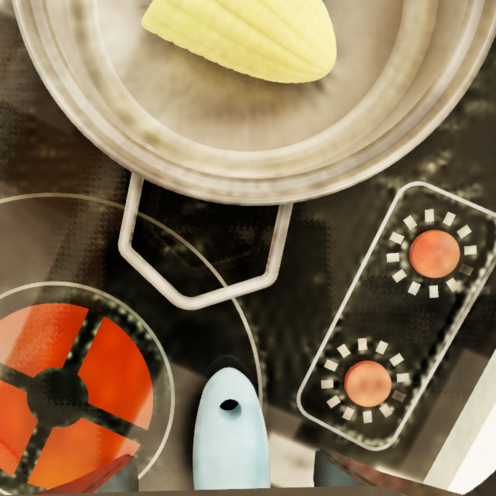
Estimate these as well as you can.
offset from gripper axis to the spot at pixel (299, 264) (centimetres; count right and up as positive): (1.9, 4.4)
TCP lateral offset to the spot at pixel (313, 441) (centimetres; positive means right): 2.3
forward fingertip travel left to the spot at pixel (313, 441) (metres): 0.006
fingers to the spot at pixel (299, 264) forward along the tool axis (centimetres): 2.6
